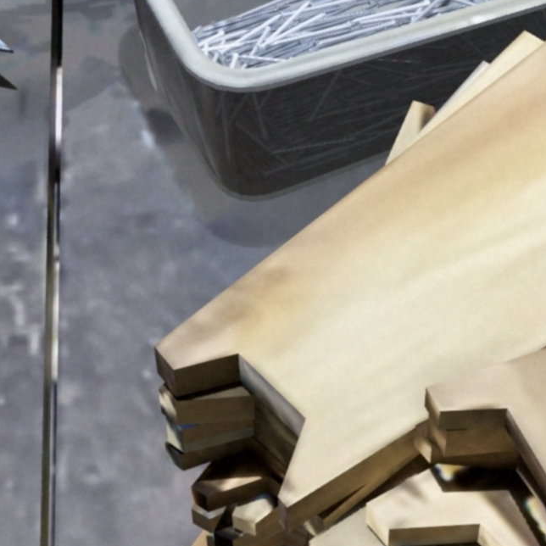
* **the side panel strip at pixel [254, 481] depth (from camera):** 46.3 centimetres
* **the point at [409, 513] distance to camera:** 41.4 centimetres
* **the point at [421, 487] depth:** 41.9 centimetres
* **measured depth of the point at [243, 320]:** 44.1 centimetres
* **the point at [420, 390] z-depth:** 42.7 centimetres
